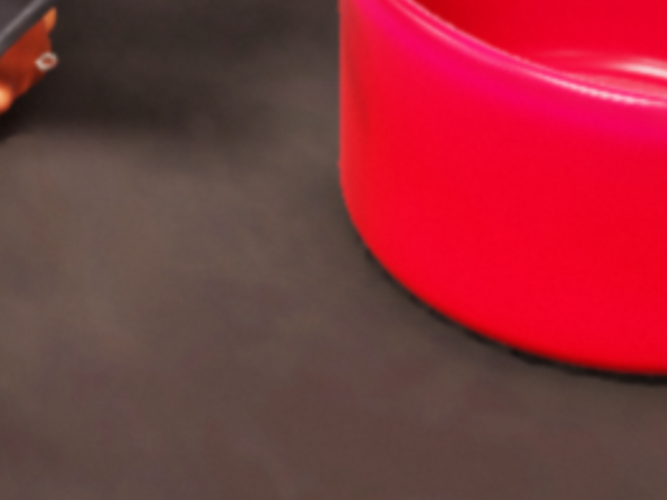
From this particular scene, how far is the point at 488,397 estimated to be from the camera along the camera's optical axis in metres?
0.965

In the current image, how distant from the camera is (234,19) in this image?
1096mm

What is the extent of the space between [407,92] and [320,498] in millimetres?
105

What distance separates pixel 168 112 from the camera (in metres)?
1.054

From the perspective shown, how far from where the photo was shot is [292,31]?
1094 millimetres

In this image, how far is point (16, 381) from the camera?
0.949 meters

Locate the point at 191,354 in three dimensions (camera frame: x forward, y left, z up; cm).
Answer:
(96.6, 3.6, -2.7)

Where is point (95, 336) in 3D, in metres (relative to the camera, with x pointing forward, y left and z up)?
(0.968, 0.061, -0.022)

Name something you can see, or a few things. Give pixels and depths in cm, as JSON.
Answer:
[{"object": "big red pot", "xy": [625, 1], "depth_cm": 108.2}]

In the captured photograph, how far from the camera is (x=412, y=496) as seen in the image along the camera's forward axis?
930 millimetres

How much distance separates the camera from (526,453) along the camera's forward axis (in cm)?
94.8

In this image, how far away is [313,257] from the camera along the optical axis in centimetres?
100.5
